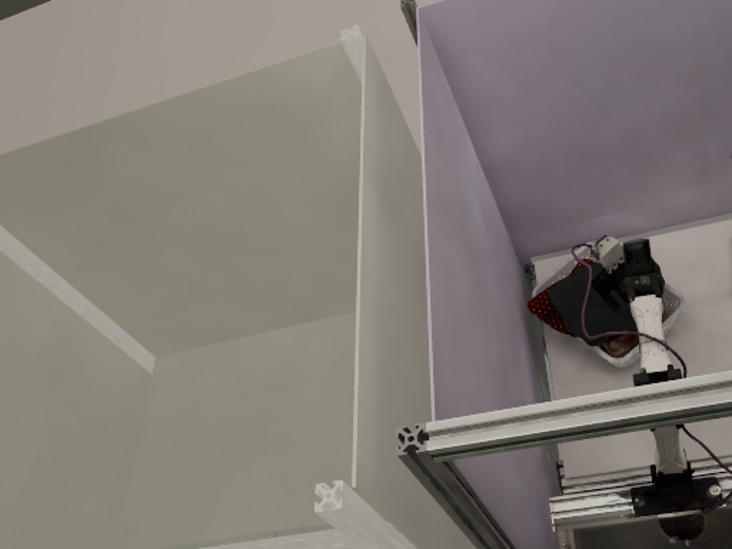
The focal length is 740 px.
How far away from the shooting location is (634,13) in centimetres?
163.0

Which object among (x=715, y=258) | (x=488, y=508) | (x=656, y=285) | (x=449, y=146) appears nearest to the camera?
(x=488, y=508)

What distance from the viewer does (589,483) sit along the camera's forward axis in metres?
1.820

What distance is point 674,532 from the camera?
1.659 m

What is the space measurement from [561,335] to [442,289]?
0.956 m

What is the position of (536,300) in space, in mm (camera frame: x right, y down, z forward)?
(472, 73, 2021)

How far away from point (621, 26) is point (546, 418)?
110.9 centimetres

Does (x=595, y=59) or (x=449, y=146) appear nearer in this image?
(x=449, y=146)

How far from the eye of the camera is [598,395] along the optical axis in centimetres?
87.0

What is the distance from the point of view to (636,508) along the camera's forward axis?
172.1 cm

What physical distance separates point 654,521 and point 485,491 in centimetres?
71.6

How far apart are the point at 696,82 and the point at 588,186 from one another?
39.6 cm

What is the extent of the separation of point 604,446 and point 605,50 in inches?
37.81

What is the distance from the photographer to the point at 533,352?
7.121ft

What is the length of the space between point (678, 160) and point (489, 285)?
0.689m

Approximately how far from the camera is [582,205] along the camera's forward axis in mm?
2107

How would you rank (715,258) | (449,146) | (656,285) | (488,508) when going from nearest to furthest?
1. (488,508)
2. (656,285)
3. (449,146)
4. (715,258)

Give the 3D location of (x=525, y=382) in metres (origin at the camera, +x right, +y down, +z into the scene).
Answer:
(0.412, 0.278, 1.880)

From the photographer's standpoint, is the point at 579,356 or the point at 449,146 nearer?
the point at 449,146

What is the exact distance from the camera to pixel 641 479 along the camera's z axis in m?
1.770

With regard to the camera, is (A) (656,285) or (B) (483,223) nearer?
(A) (656,285)

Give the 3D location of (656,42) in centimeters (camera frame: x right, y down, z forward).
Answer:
(66.0, -52.4, 168.3)

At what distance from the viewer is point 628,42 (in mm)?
1686
